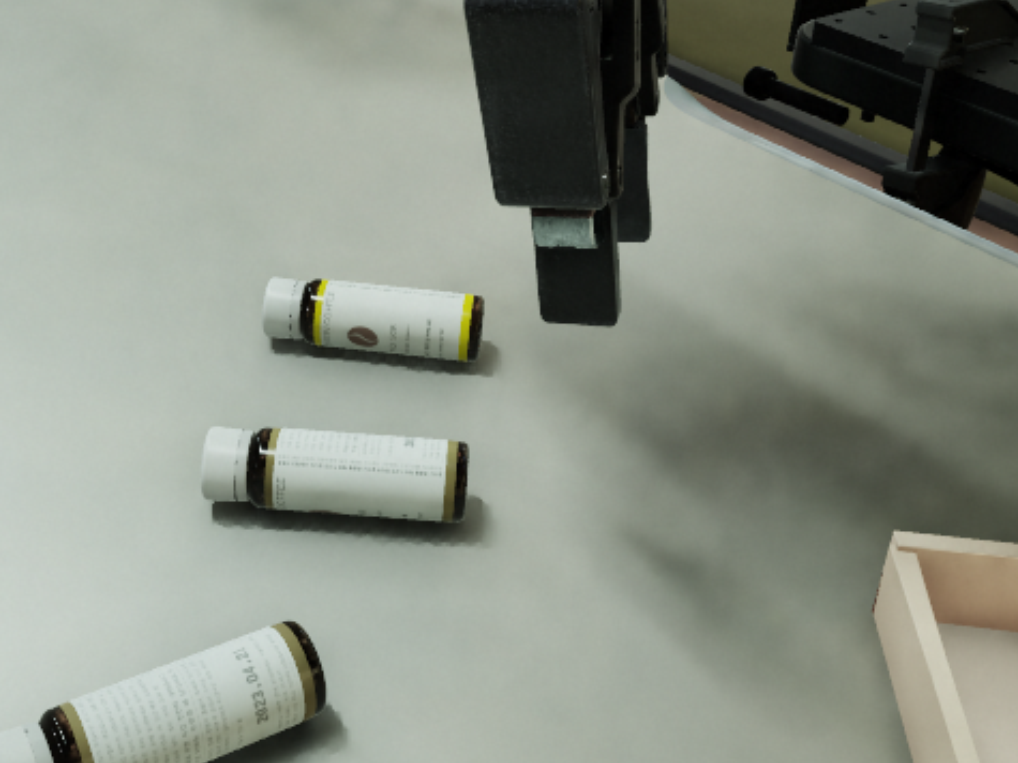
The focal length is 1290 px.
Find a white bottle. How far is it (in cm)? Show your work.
Position in the image: (337, 313)
Edge pixels: (289, 309), (482, 329)
Size in pixels = sqrt((482 - 289)^2 + (329 - 309)^2) = 194 px
True size ≈ 6.9 cm
Depth = focal length * true size / size in pixels = 1290 * 6.9 / 194 = 45.9 cm
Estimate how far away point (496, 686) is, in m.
0.331
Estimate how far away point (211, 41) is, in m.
0.753
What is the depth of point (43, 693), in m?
0.322
